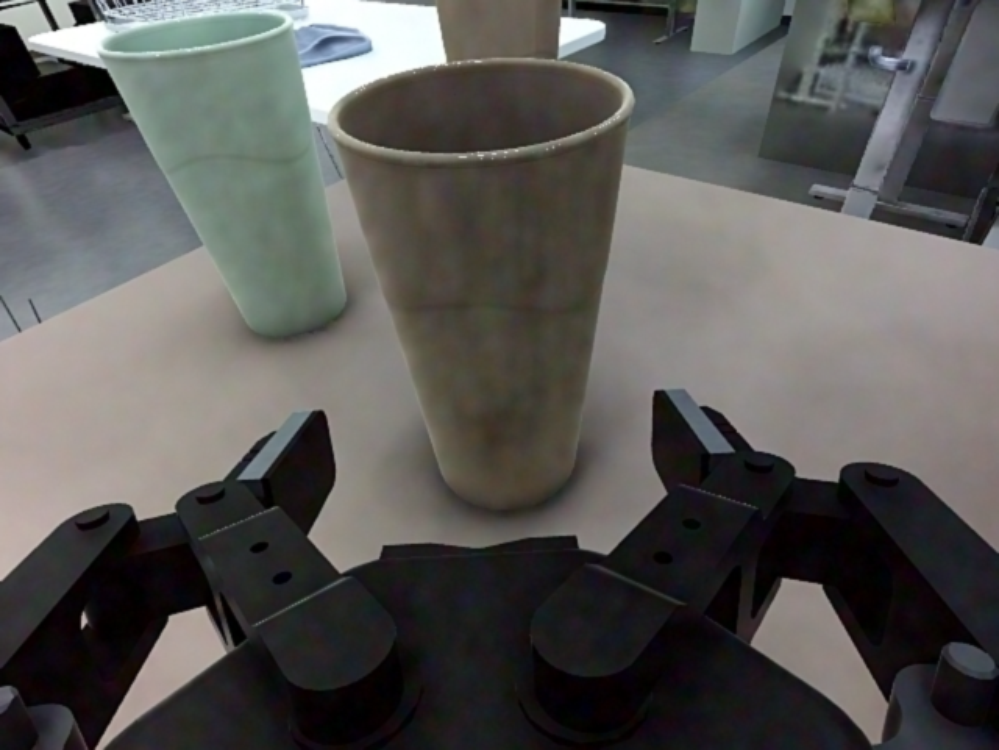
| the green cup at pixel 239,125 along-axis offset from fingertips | 0.14 metres |
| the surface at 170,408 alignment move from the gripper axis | left: 0.18 metres, then down: 0.06 metres |
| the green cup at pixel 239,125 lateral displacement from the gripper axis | left: 0.12 metres |
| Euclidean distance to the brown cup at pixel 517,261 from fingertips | 0.04 metres |
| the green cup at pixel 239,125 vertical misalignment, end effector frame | up: 0.08 metres |
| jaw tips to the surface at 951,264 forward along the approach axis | 0.23 metres |
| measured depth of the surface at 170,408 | 0.31 metres |
